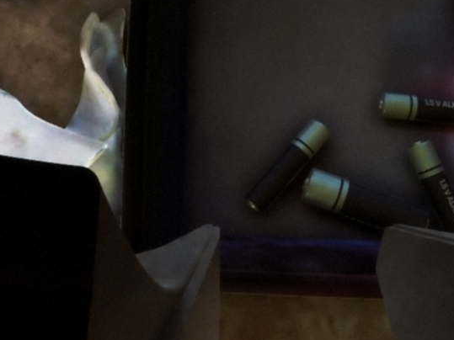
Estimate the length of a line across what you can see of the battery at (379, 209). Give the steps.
Real size ≈ 5.0 cm
Opposite edges: (303, 182), (427, 226)
Size in pixels = √((427 − 303)² + (226 − 182)²) = 132 px
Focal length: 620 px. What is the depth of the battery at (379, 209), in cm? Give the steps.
Depth = focal length × real size / size in pixels = 620 × 5.0 / 132 = 23.5 cm
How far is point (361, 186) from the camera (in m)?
0.245
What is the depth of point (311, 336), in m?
0.253
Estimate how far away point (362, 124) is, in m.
0.259
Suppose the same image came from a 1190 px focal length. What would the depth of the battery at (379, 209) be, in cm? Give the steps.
Depth = focal length × real size / size in pixels = 1190 × 5.0 / 132 = 45.1 cm
